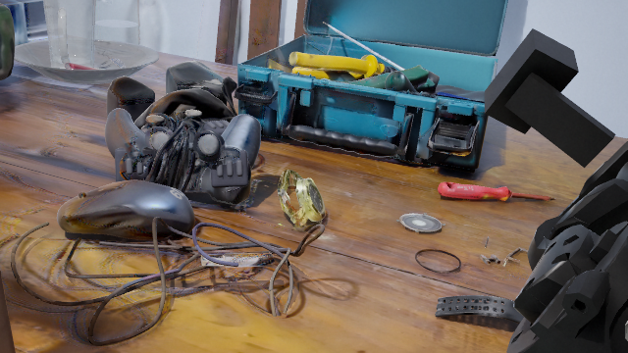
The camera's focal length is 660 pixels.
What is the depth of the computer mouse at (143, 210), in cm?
55.9
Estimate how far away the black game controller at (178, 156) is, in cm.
62.4
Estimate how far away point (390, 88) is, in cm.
78.6
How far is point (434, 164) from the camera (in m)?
0.816
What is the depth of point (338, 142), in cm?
81.6
